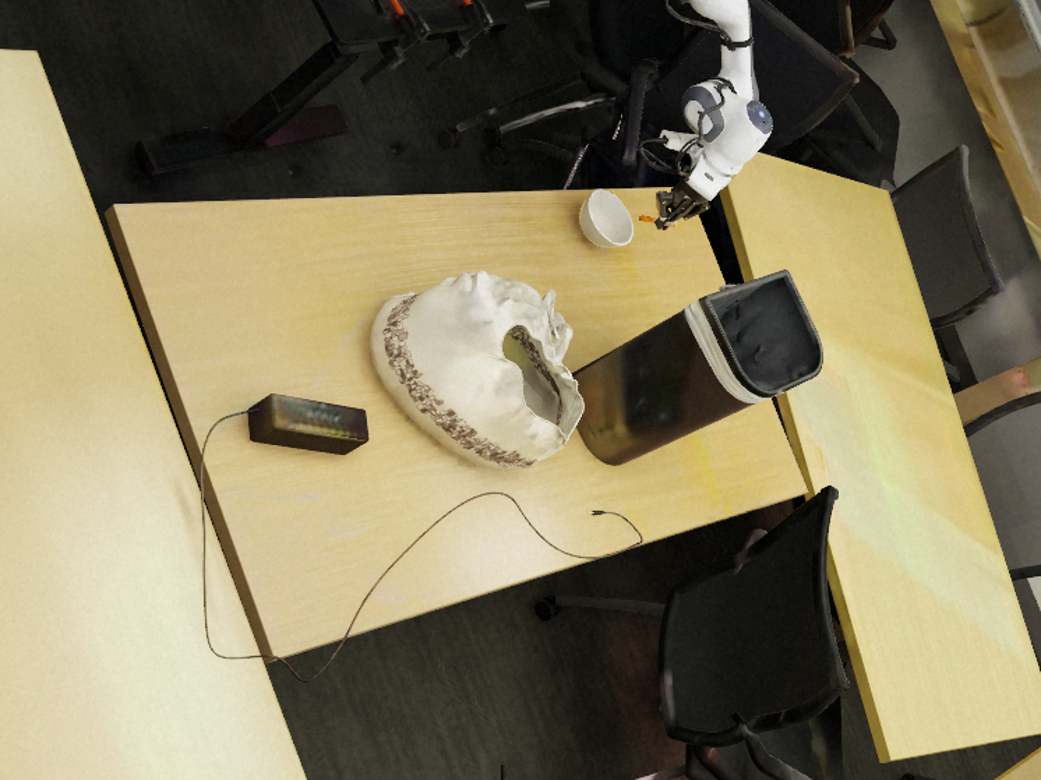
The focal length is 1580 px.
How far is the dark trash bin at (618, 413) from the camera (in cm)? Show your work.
True size ≈ 21.1 cm
Edge pixels: (623, 343), (678, 439)
Apparent size = sqrt((678 - 623)^2 + (439 - 343)^2) = 111 px
Distance from the camera = focal length * true size / apparent size = 1580 * 21.1 / 111 = 300.3 cm
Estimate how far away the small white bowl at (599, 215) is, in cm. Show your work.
True size ≈ 13.1 cm
Edge pixels: (584, 199), (627, 242)
Apparent size = sqrt((627 - 584)^2 + (242 - 199)^2) = 61 px
Distance from the camera = focal length * true size / apparent size = 1580 * 13.1 / 61 = 339.3 cm
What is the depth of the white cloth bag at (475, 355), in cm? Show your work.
True size ≈ 36.0 cm
Edge pixels: (449, 276), (514, 469)
Apparent size = sqrt((514 - 449)^2 + (469 - 276)^2) = 204 px
Distance from the camera = focal length * true size / apparent size = 1580 * 36.0 / 204 = 278.8 cm
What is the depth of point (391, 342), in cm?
271.2
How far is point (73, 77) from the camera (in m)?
3.457
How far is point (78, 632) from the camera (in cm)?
217.9
